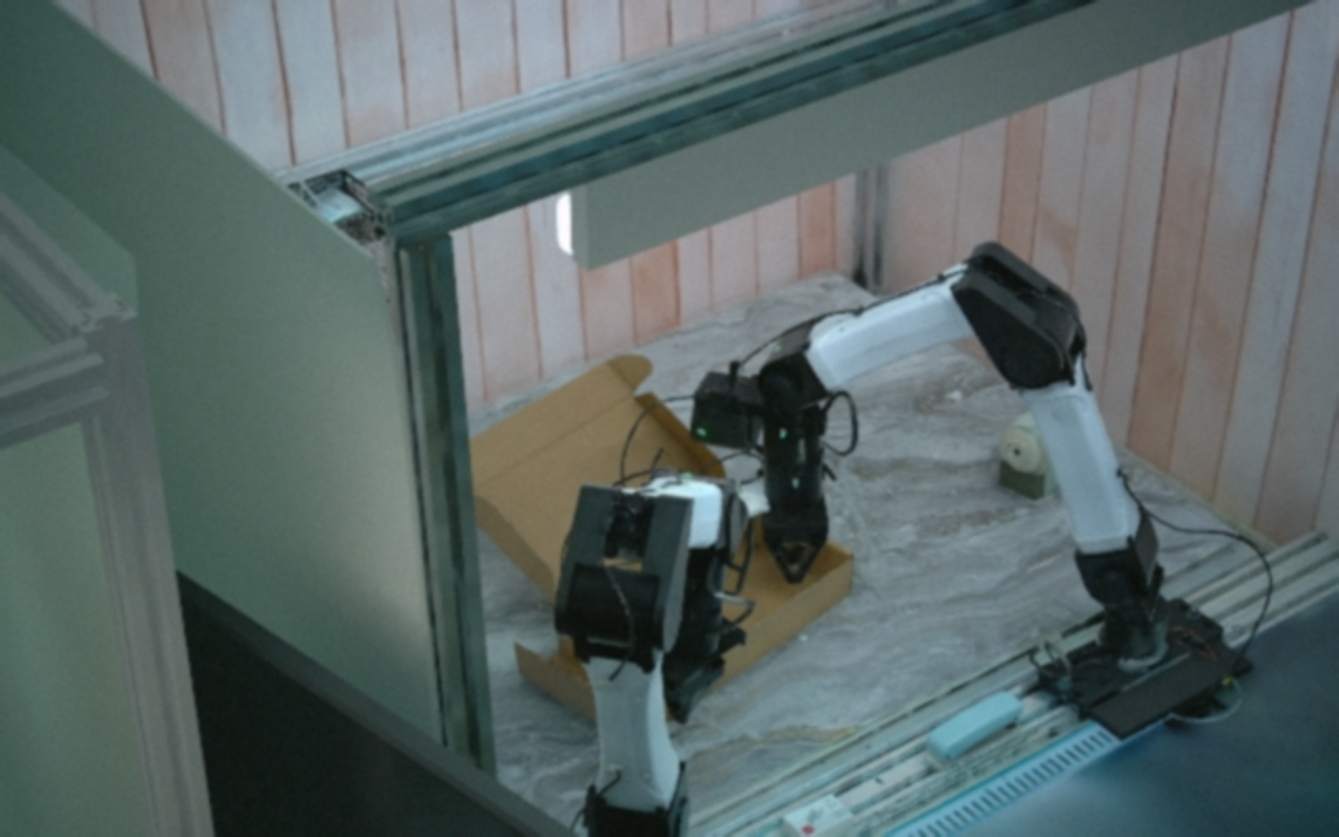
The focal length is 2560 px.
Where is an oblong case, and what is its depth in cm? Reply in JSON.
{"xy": [942, 741], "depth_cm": 244.0}
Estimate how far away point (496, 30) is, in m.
2.774
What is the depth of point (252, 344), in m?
1.650
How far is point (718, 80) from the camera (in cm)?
155.5
